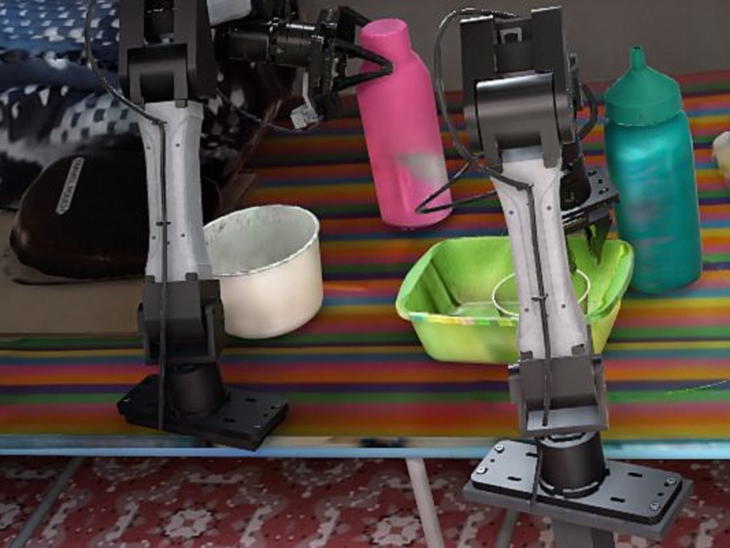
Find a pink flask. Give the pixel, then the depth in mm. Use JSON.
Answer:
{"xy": [404, 114], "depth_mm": 2069}

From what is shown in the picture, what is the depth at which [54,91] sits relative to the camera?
2378mm

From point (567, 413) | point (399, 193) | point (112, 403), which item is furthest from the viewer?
point (399, 193)

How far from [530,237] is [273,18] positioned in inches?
28.29

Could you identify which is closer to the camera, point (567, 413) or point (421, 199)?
point (567, 413)

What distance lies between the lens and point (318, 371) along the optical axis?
190.6 cm

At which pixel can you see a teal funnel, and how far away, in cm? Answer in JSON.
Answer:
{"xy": [640, 91], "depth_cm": 180.1}

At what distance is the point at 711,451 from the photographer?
64.87 inches

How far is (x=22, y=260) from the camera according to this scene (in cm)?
224.1

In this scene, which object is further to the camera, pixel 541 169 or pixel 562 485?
pixel 562 485

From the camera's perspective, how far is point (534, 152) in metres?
1.470

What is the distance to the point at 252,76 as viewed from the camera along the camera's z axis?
94.28 inches

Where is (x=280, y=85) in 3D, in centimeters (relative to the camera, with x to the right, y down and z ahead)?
(-12.9, -28.6, 253.1)

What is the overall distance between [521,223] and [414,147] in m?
0.625

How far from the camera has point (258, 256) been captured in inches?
82.08

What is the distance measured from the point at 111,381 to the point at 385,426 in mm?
378

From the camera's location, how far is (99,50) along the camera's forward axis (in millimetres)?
2307

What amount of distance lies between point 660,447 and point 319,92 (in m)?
0.696

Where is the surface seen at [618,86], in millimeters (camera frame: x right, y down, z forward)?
(277, -204, 1820)
